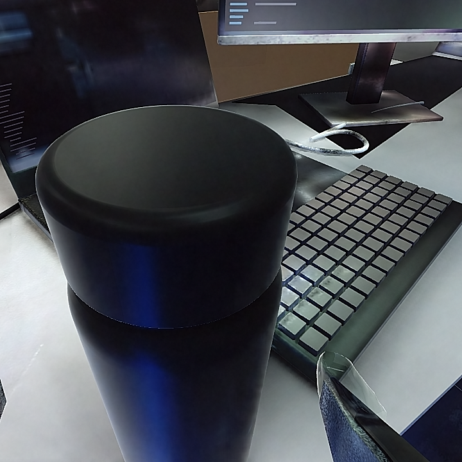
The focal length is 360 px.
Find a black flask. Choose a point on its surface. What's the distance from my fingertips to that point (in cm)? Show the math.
Where the fingertips would meet: pixel (166, 388), depth ≈ 10.0 cm
Black flask: pixel (193, 359), depth ≈ 9.4 cm
Forward = object depth - fingertip depth = 9.4 - 10.0 = -0.6 cm
Right of the fingertips ≈ 0.8 cm
Down from the fingertips ≈ -1.0 cm
Straight-line distance = √(forward² + right² + down²) = √((-0.6)² + 0.8² + (-1.0)²) = 1.4 cm
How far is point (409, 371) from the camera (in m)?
0.276
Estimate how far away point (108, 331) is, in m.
0.095
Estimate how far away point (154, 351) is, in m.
0.093
